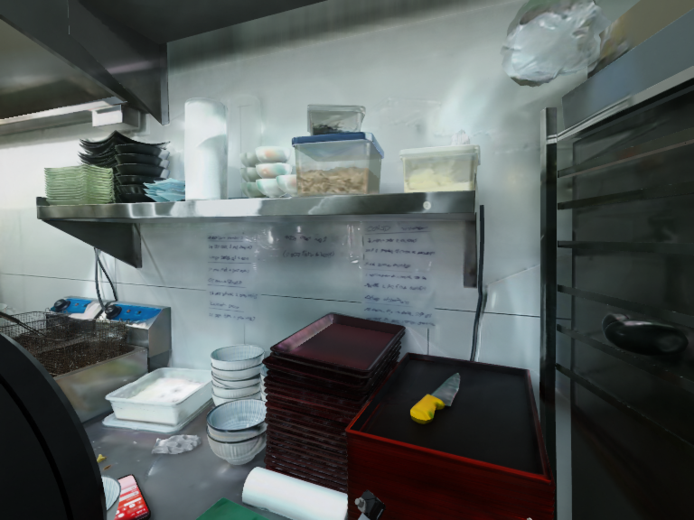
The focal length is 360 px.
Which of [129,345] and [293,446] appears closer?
[293,446]

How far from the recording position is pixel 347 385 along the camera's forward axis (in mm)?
687

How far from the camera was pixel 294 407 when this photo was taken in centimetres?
75.3

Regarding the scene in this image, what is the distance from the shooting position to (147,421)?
103.0 centimetres

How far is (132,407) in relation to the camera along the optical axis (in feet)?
3.363

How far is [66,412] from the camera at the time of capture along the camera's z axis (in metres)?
0.114

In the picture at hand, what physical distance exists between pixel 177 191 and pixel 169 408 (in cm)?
60.1

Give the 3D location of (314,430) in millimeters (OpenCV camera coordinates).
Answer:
(-67, 347, 728)

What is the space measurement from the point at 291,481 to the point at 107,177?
0.971 m

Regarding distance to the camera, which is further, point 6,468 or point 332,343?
point 332,343

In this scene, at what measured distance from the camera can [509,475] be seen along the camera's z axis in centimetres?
49.6

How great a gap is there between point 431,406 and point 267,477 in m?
0.360

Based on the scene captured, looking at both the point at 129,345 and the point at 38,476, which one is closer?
the point at 38,476

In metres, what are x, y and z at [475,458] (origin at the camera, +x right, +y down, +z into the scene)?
(0.196, 0.302, 0.543)

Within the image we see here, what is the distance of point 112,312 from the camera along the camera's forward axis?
1.277 metres

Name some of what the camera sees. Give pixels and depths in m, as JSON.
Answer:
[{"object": "knife", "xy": [435, 401], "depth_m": 0.692}, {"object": "standing kitchen roll", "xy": [210, 149], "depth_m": 0.851}, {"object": "dark tray", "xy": [365, 349], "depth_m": 0.846}]

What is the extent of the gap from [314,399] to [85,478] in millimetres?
649

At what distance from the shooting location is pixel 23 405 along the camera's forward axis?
0.107 m
